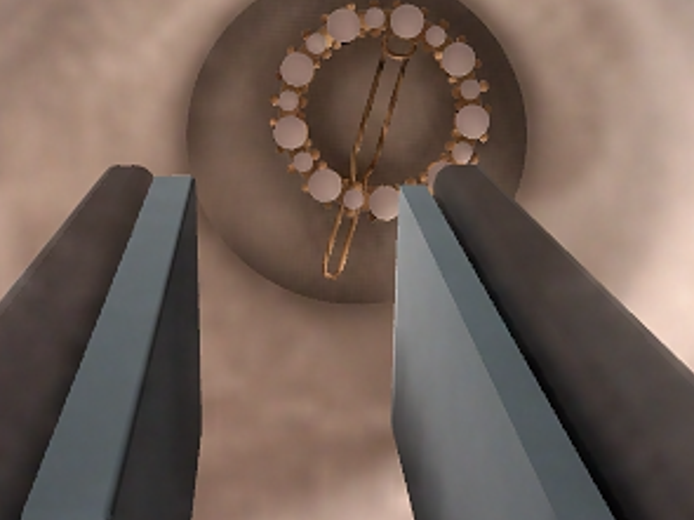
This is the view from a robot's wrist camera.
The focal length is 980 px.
[request] Can you tell me whether the surface at (666, 172) or the surface at (558, 356) is closer to the camera?
[reply] Closer: the surface at (558, 356)
[request] Tell me how far it is between the surface at (243, 429) and the surface at (114, 109). Answer in inches. No need to be exact.
[reply] Estimated: 2 in.
[request] Judge whether the surface at (114, 109) lies more than 3 in away from the camera. True or false?
[reply] True.
[request] Depth-wise, the surface at (243, 45) or the surface at (243, 429): which comes first?
[reply] The surface at (243, 429) is closer to the camera.
[request] Camera distance of the surface at (589, 241) (inches)? No need to be exact.
[reply] Roughly 5 in.
[request] Any idea how far the surface at (558, 356) is from the surface at (243, 45) (inches)? No need to be exact.
[reply] That's roughly 6 in.
[request] Range to the surface at (358, 203) (inches)? No need to be exact.
[reply] It's 7 in away.
